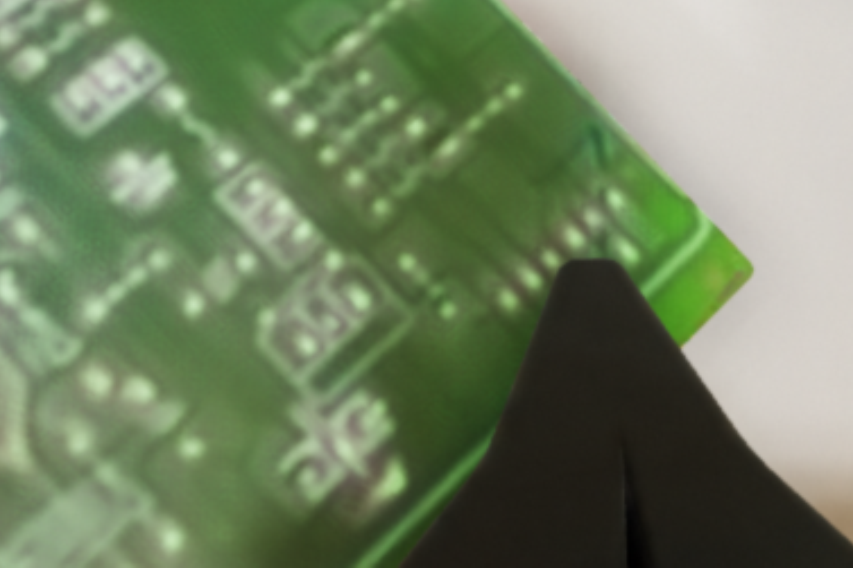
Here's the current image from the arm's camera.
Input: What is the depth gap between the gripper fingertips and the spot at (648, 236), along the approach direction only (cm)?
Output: 1.5 centimetres.
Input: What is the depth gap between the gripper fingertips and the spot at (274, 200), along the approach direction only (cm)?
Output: 1.3 centimetres.
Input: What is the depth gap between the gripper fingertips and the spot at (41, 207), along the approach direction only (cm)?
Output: 0.9 centimetres.
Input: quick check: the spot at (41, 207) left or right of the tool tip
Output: Left.
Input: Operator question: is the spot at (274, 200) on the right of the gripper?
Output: Nope.
